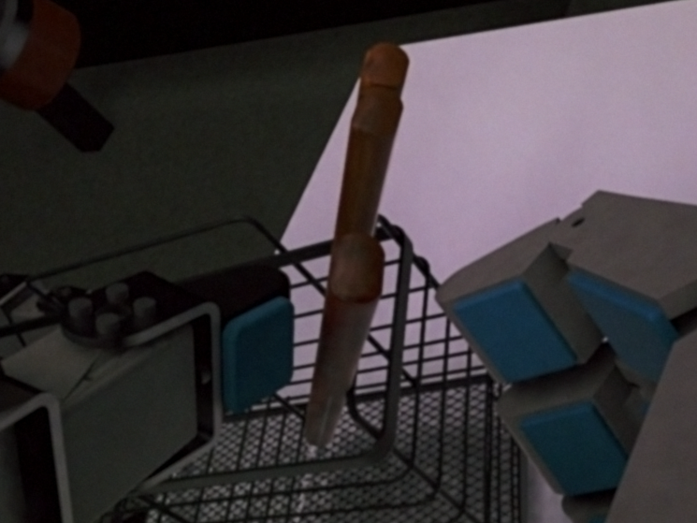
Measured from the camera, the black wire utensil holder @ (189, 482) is 26 centimetres away.
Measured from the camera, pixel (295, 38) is 207 centimetres away.
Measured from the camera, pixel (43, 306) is 41 centimetres away.
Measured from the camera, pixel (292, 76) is 199 centimetres away.
